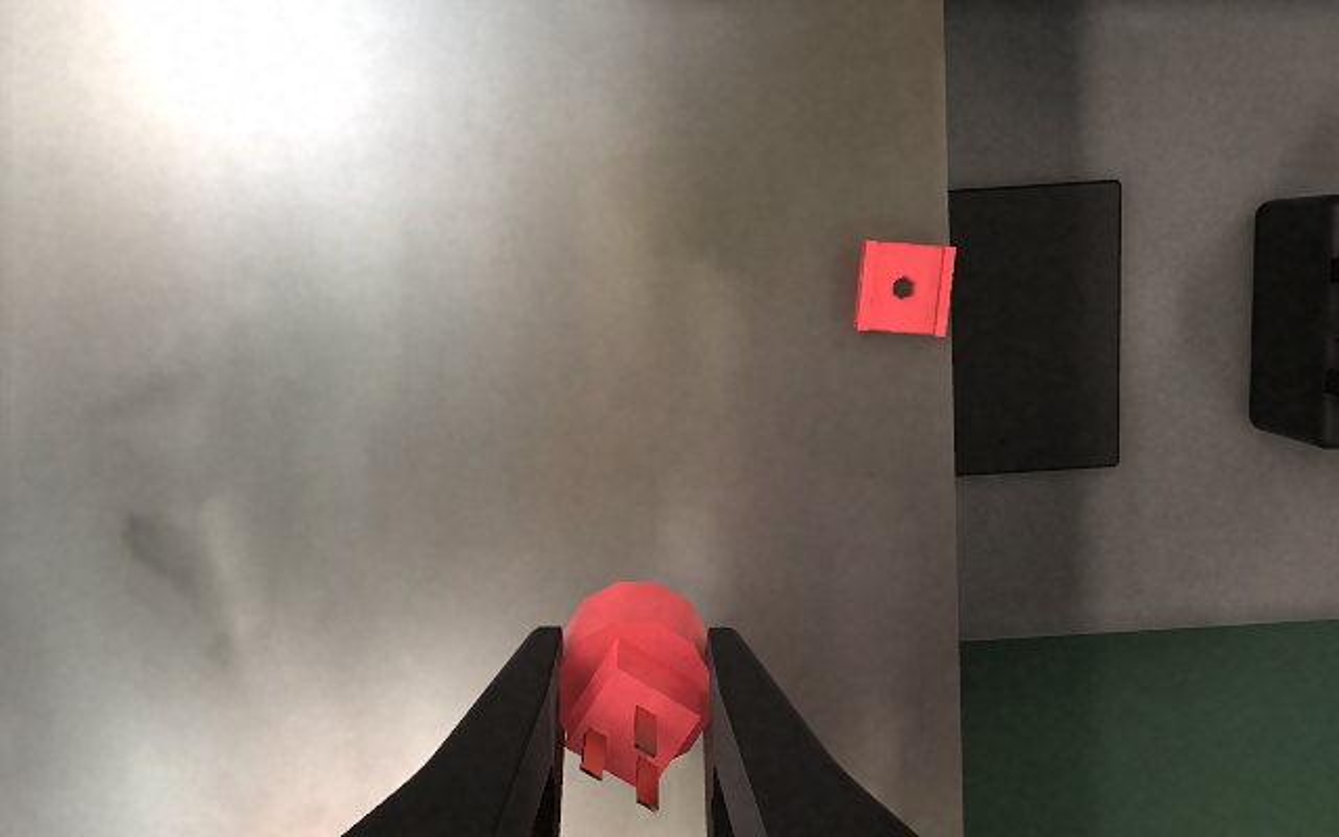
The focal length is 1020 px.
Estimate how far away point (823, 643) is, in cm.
16.9
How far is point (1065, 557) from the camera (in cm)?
73.9
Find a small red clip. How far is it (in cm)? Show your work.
Location: (904, 258)
Endpoints: (858, 283), (949, 293)
Apparent span = √((949 - 858)² + (293 - 283)²) = 92 px
Physical span ≈ 1.4 cm
Distance = focal length × physical span / apparent span = 1020 × 1.4 / 92 = 15.5 cm
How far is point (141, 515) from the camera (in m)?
0.166
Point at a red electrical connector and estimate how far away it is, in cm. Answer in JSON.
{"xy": [609, 660], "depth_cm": 10.5}
